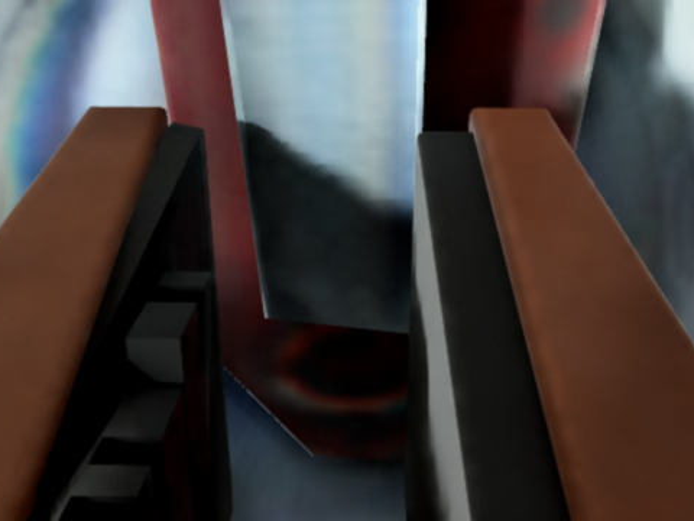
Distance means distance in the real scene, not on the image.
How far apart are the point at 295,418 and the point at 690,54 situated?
0.048m

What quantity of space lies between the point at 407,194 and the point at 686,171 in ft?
0.151

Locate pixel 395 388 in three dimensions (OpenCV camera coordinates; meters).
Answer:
(0.004, 0.011, 0.100)

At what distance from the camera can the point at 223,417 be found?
6.8cm

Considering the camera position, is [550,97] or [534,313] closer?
[534,313]

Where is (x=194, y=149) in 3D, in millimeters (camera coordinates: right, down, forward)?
(-8, -6, 56)

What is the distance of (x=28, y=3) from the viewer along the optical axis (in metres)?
0.102

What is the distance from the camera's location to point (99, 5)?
0.342ft

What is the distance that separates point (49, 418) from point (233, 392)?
0.070 metres

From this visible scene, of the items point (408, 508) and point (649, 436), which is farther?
point (408, 508)

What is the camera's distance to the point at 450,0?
7.6 cm

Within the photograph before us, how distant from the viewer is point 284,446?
108mm

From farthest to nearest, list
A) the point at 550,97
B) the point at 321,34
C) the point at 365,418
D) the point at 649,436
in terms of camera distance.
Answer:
the point at 365,418 → the point at 550,97 → the point at 321,34 → the point at 649,436

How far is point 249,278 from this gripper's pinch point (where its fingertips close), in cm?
2.7

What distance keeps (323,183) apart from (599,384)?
31 mm

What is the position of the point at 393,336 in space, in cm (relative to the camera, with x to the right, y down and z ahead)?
(0.4, 0.7, 9.6)

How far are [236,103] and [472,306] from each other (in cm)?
2.3

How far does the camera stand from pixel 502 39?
0.077 metres

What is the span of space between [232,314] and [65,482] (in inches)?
2.34

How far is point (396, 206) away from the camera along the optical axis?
0.068 meters

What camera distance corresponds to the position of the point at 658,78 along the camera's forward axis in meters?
0.103

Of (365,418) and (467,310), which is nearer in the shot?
(467,310)

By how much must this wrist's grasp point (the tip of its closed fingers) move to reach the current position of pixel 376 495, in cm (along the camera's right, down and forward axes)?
(0.4, 1.9, 4.1)

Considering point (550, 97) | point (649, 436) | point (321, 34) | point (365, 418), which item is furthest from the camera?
point (365, 418)

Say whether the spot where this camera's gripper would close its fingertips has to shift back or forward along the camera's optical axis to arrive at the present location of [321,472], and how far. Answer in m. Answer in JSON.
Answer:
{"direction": "forward", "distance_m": 0.041}

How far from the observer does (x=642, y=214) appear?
0.106 metres

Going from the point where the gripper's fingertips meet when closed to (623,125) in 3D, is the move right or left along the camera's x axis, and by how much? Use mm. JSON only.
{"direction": "right", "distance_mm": 28}
